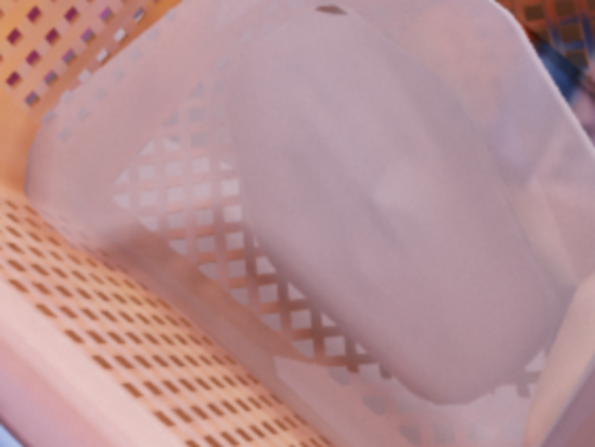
Q1. For the point at x=119, y=412 and the translucent whitish packaging located at x=356, y=90, which is farther from the camera?
A1. The translucent whitish packaging located at x=356, y=90

Q2. How far back from the lens is the point at x=17, y=183?
A2. 28.6 centimetres

Q3. what is distance between the point at x=17, y=183 and the translucent whitish packaging located at x=356, y=90
A3. 11.5 centimetres

